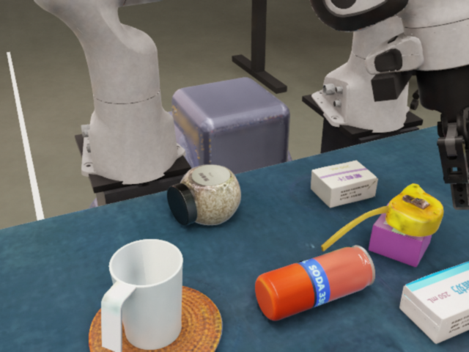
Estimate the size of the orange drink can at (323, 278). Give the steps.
True size: about 15.2 cm
Edges: (257, 301), (372, 262)
Size in pixels = sqrt((372 - 257)^2 + (301 - 262)^2) = 121 px
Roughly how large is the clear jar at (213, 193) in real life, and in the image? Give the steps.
True size: about 9.5 cm
Edges: (202, 165), (224, 221)
Size in pixels = sqrt((224 - 202)^2 + (221 - 165)^2) = 60 px
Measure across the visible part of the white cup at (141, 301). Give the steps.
True size: about 12.1 cm
Edges: (140, 348), (143, 239)
Size in pixels = sqrt((143 - 140)^2 + (348 - 239)^2) = 109 px
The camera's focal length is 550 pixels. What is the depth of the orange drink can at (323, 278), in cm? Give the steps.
Distance = focal length * true size / size in pixels = 550 * 15.2 / 121 = 69.1 cm
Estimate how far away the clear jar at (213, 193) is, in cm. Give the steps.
Distance = focal length * true size / size in pixels = 550 * 9.5 / 60 = 87.1 cm
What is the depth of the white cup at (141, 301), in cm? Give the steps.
Distance = focal length * true size / size in pixels = 550 * 12.1 / 109 = 61.1 cm
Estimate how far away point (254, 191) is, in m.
0.910
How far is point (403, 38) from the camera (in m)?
0.590
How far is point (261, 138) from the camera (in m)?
1.139
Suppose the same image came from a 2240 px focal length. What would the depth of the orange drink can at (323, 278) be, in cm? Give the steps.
Distance = focal length * true size / size in pixels = 2240 * 15.2 / 121 = 281.4 cm
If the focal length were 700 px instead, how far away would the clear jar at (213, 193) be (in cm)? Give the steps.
Distance = focal length * true size / size in pixels = 700 * 9.5 / 60 = 110.8 cm
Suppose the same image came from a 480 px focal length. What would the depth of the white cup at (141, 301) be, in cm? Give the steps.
Distance = focal length * true size / size in pixels = 480 * 12.1 / 109 = 53.3 cm
